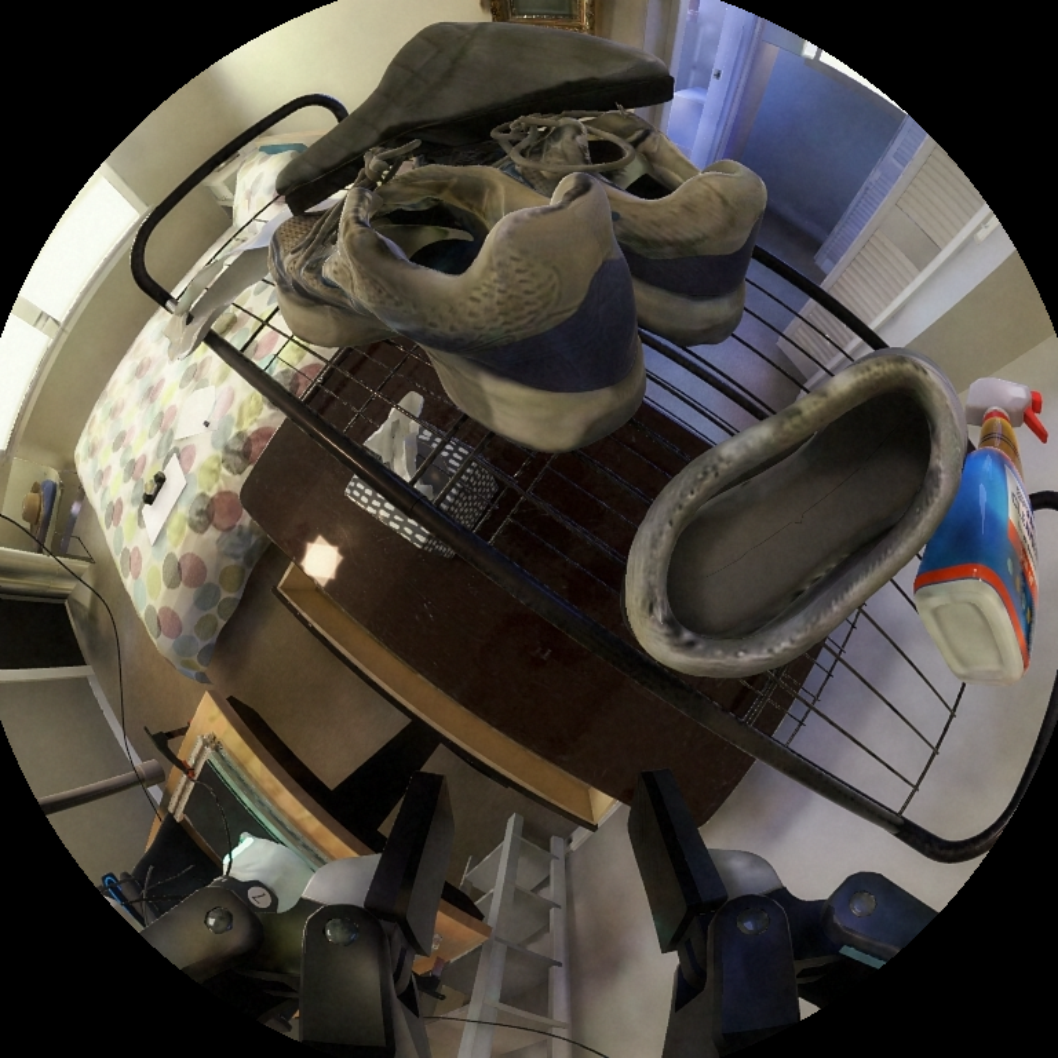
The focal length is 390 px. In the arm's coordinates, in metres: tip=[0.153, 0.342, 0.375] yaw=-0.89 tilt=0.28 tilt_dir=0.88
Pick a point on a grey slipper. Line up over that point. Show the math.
Grey slipper: at (802, 528)
Spot straight below the gripper: (549, 631)
Offset right in the picture ≈ 0.124 m
Offset up in the picture ≈ 0.076 m
Picture right, in the arm's axes = (cos(yaw), sin(yaw)) = (cos(-0.89), sin(-0.89)) = (0.629, -0.777)
Picture up, in the arm's axes = (-sin(yaw), cos(yaw)) = (0.777, 0.629)
Move = offset right × picture right + offset up × picture up = 0.124 × (0.629, -0.777) + 0.076 × (0.777, 0.629) = (0.137, -0.049) m
New position = tip + move = (0.153, 0.342) + (0.137, -0.049) = (0.290, 0.293) m
Length of the move = √(0.137² + (-0.049)²) = 0.145 m
Lined up before the move (within 0.02 m)? 0.145 ≥ 0.02, so no
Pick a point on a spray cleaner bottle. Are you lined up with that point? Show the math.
Spray cleaner bottle: at (958, 612)
Spot straight below the gripper: (549, 631)
Offset right in the picture ≈ 0.231 m
Offset up in the picture ≈ 0.024 m
Picture right, in the arm's axes = (cos(yaw), sin(yaw)) = (cos(-0.89), sin(-0.89)) = (0.629, -0.777)
Picture up, in the arm's axes = (-sin(yaw), cos(yaw)) = (0.777, 0.629)
Move = offset right × picture right + offset up × picture up = 0.231 × (0.629, -0.777) + 0.024 × (0.777, 0.629) = (0.164, -0.164) m
New position = tip + move = (0.153, 0.342) + (0.164, -0.164) = (0.317, 0.178) m
Length of the move = √(0.164² + (-0.164)²) = 0.232 m
Lined up (within 0.02 m)? 0.232 ≥ 0.02, so no
